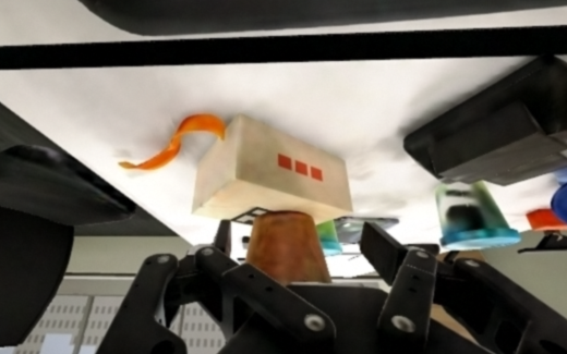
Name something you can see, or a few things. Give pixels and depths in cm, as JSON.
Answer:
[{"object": "green cup", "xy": [481, 214], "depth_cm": 29.4}, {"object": "beige box", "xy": [278, 166], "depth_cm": 20.1}]

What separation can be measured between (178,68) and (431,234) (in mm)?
619

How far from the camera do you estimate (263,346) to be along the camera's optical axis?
0.06m

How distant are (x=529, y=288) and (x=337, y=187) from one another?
163.2 centimetres

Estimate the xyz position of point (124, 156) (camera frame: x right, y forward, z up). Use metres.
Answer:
(-0.174, 0.243, 0.022)

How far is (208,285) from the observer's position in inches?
3.97

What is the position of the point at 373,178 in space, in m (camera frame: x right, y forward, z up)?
(0.109, 0.314, -0.003)

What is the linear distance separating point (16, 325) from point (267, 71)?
1.52 metres

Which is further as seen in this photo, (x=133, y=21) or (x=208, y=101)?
(x=208, y=101)

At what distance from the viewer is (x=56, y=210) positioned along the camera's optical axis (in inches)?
37.41

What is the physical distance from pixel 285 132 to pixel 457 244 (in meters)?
0.26

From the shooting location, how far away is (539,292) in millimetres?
1251

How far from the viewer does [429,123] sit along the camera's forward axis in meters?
0.22

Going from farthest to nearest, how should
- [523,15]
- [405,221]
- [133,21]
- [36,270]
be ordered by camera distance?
[36,270]
[405,221]
[523,15]
[133,21]

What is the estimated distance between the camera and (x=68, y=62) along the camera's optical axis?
15.1 cm

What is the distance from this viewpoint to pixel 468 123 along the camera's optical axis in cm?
19.5

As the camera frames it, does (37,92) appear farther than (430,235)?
No

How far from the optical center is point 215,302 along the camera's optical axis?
10.3cm
